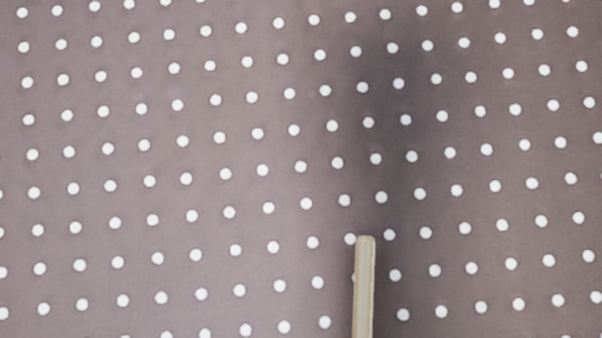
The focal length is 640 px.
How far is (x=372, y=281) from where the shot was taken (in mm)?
193

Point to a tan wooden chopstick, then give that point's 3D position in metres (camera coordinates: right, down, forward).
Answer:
[364, 271], at (0.019, 0.031, 0.194)

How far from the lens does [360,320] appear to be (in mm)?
191

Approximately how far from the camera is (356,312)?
192 mm

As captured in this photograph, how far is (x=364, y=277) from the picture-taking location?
19.3 cm

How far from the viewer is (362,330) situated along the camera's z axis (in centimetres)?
19.1

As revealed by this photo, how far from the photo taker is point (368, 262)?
0.637ft

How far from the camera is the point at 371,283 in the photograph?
0.193 meters

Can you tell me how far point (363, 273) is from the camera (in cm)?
19.3

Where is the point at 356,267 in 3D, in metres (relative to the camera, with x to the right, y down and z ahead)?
(0.017, 0.030, 0.194)

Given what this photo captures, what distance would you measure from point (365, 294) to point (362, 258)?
0.011 meters

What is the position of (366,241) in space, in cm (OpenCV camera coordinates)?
(2.0, 2.2, 19.5)
